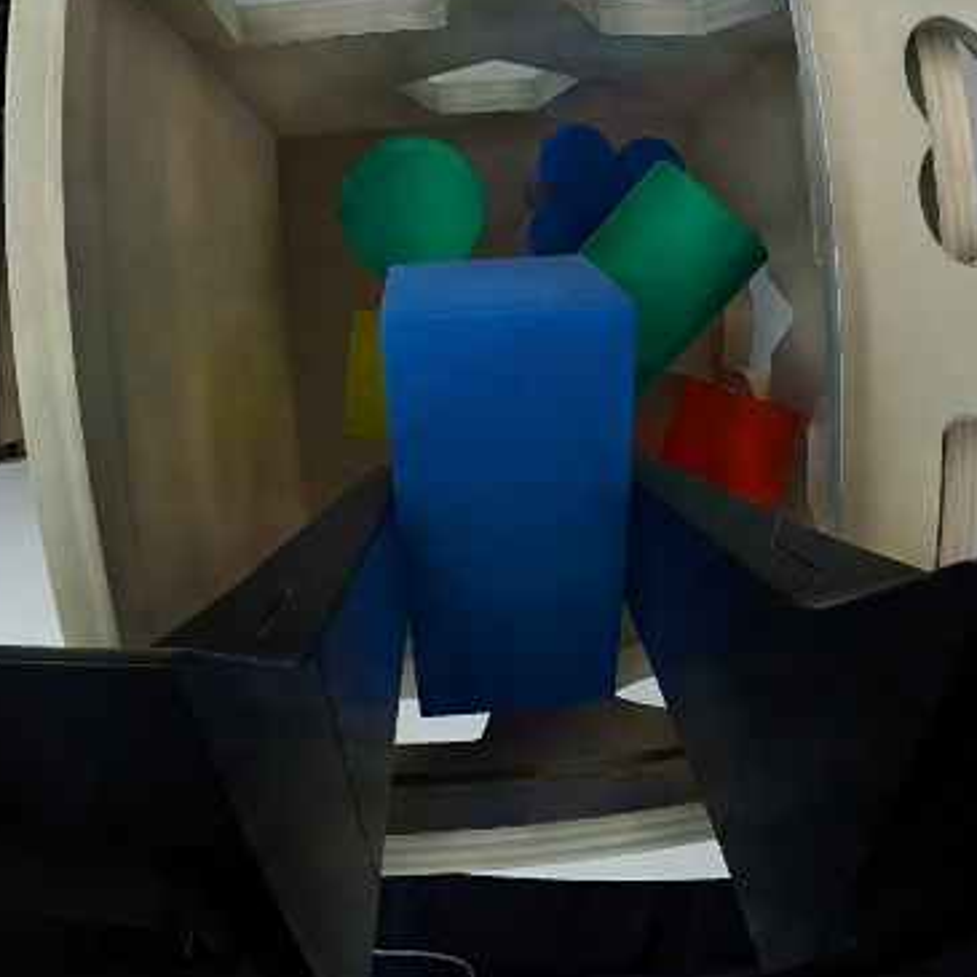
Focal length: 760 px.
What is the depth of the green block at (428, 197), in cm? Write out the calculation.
Real size ≈ 2.9 cm
Opposite edges: (337, 222), (481, 184)
Size in the image = √((481 − 337)² + (222 − 184)²) = 149 px
Distance = focal length × real size ÷ size in the image = 760 × 2.9 ÷ 149 = 14.8 cm
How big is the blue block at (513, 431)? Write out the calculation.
Real size ≈ 6.3 cm
Opposite edges: (505, 259), (528, 708)
Size in the image = √((528 − 505)² + (708 − 259)²) = 450 px
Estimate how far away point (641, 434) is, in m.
0.17
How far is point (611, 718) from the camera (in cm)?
11.5
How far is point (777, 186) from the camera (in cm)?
15.6
